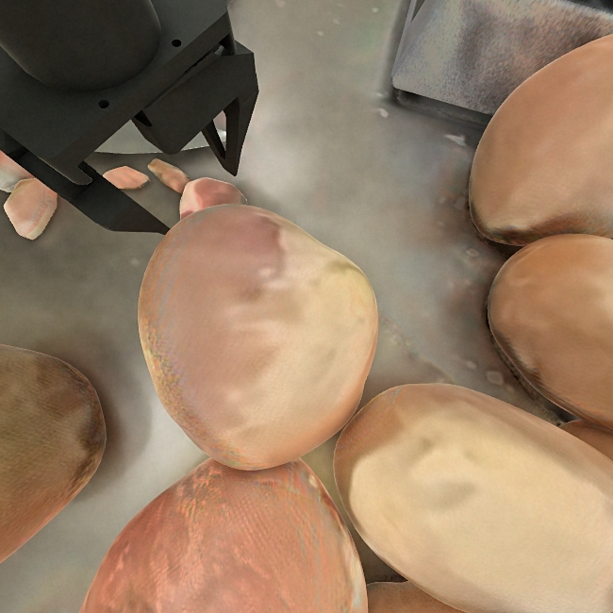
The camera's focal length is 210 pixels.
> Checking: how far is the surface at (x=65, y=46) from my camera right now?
7.3 centimetres.
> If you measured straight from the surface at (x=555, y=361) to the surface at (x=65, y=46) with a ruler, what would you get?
28.7 centimetres.
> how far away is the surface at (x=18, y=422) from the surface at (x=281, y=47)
40.2 centimetres.
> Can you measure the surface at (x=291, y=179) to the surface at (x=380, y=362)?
19.6 centimetres.
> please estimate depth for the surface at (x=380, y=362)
18.5 centimetres.
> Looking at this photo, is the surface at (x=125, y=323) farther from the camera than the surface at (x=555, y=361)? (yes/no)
Yes.
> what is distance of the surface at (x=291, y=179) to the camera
21.4 centimetres.
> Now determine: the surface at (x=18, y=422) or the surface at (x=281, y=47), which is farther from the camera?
The surface at (x=281, y=47).
